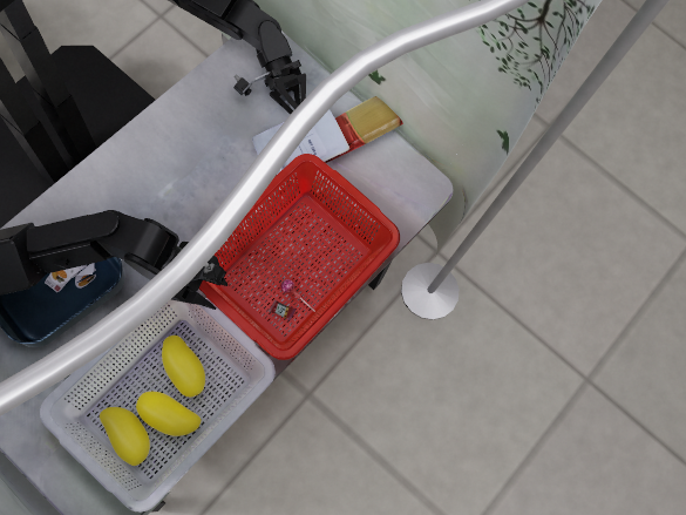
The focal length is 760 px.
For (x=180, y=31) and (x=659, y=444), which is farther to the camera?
(x=180, y=31)

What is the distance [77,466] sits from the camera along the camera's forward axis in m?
1.390

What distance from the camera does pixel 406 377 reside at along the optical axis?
224.9 centimetres

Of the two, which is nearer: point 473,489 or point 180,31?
point 473,489

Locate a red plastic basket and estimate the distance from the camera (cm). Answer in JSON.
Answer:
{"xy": [282, 346], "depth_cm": 144.3}

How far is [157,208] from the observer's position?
155.7 centimetres

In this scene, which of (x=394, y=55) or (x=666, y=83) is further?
(x=666, y=83)

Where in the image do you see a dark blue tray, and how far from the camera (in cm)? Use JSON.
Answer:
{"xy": [43, 319], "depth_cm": 146.1}

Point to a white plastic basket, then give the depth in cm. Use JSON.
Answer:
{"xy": [154, 489], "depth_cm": 130.5}

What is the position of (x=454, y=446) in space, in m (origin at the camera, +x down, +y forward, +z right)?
(0.548, 2.201, 0.323)

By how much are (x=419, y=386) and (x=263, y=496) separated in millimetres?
547

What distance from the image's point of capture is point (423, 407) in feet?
7.305

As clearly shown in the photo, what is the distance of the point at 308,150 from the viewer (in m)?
1.602

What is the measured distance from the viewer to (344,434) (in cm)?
218.1

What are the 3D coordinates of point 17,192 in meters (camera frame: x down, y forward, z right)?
(-0.173, 2.046, -0.874)

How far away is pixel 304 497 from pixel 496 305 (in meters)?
0.814

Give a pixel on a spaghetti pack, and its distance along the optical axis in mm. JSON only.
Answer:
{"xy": [379, 120], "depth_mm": 1642}

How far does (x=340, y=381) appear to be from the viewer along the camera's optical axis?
222.6 centimetres

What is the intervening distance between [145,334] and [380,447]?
980 millimetres

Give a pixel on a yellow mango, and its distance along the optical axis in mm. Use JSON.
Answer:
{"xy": [183, 366], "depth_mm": 1406}

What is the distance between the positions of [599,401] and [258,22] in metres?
1.496

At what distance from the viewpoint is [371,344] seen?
2.269m
